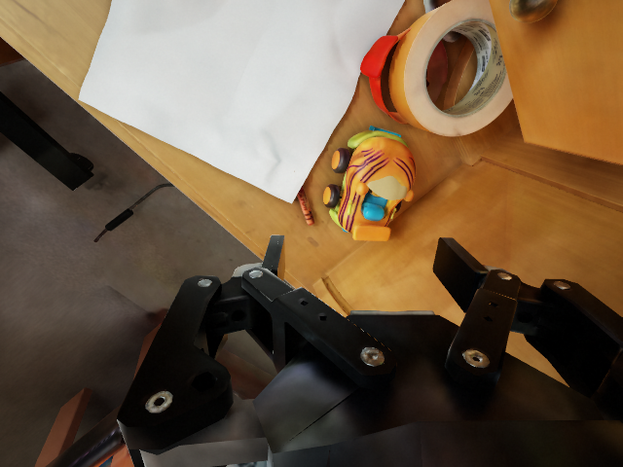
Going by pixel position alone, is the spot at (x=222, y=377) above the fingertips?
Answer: No.
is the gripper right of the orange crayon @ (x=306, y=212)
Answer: Yes
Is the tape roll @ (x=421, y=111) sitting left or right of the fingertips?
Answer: Should be right.
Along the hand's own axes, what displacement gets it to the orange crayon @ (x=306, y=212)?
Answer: The fingertips will meet the orange crayon @ (x=306, y=212) after a gripper-frame move of 3.0 cm to the left, 4.9 cm down and 18.9 cm forward.
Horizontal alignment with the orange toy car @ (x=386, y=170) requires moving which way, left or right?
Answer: The orange toy car @ (x=386, y=170)? right.
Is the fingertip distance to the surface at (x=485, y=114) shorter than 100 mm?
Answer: No
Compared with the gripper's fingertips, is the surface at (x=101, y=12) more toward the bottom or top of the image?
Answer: The surface at (x=101, y=12) is closer to the top edge than the gripper's fingertips.
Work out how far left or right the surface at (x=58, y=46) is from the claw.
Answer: For the surface at (x=58, y=46): 22.9 cm to the left.
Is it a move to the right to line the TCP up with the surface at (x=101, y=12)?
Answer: No
